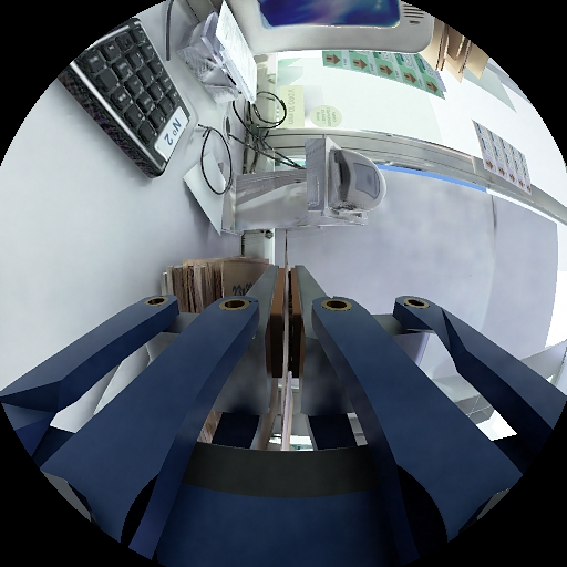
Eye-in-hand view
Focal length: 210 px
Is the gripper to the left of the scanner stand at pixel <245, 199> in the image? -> no
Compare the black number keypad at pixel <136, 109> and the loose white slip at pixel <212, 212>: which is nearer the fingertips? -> black number keypad
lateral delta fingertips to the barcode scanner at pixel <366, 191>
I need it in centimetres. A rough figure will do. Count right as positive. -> +8
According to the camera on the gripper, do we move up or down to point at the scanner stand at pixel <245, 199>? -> up
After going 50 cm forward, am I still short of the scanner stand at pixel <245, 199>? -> no
